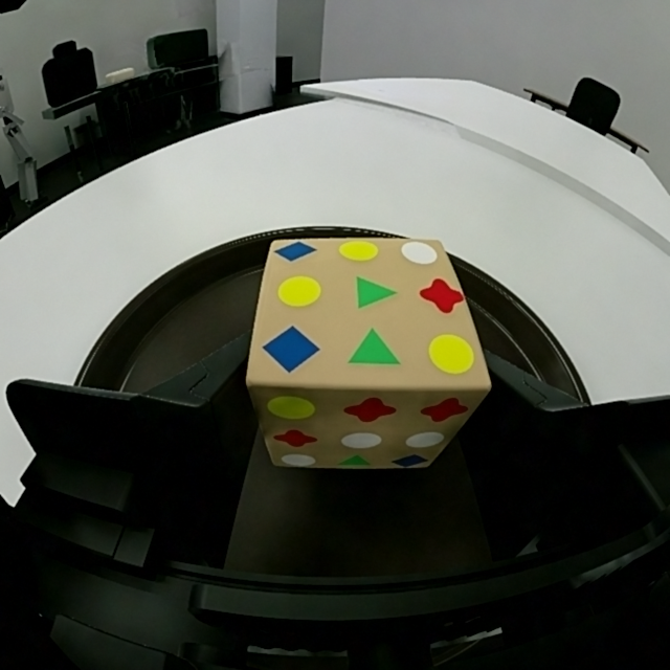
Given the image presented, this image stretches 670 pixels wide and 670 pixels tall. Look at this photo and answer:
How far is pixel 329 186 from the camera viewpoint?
309mm

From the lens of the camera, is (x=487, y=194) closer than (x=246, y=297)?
No

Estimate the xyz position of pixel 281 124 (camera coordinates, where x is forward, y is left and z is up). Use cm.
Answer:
(45.3, 8.3, 32.5)

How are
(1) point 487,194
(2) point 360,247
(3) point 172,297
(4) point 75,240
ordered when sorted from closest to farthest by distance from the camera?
1. (2) point 360,247
2. (3) point 172,297
3. (4) point 75,240
4. (1) point 487,194

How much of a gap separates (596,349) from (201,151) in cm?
47.0

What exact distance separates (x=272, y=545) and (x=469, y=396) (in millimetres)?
98

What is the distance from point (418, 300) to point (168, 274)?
16.0cm

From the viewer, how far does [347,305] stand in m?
0.085

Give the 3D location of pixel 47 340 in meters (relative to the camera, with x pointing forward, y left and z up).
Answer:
(0.171, 0.191, -0.004)

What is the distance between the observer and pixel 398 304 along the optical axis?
0.085 metres

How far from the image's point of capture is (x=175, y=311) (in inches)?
7.45

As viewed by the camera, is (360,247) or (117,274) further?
(117,274)

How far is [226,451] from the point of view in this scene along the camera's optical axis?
6.9 centimetres

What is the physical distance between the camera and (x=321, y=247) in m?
0.102

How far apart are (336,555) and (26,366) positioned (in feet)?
0.702

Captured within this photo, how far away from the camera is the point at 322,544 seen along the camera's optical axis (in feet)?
0.385

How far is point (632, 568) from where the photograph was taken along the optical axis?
0.112 feet
